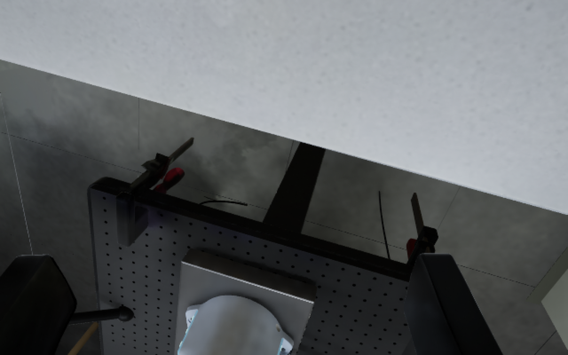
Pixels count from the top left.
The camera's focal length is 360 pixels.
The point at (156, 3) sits 30.8 cm from the camera.
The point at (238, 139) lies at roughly 131.7 cm from the camera.
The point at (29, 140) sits 151.7 cm from the camera.
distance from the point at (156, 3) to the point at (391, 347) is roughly 60.9 cm
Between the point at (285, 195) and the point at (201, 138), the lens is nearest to the point at (285, 195).
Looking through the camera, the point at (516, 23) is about 26.3 cm away.
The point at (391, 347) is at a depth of 61.4 cm.
